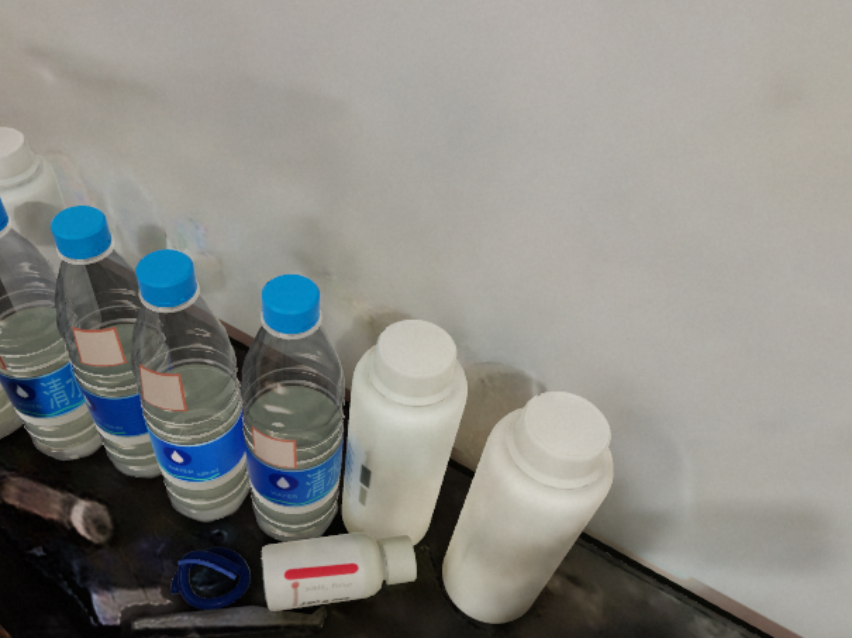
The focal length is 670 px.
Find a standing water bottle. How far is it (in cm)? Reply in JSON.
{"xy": [206, 406], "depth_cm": 39.5}
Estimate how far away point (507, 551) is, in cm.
37.8
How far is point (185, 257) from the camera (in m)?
0.35
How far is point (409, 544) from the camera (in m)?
0.45
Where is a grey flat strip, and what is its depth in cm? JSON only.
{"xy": [264, 621], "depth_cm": 45.0}
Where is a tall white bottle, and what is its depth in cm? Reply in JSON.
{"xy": [496, 558], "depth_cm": 38.9}
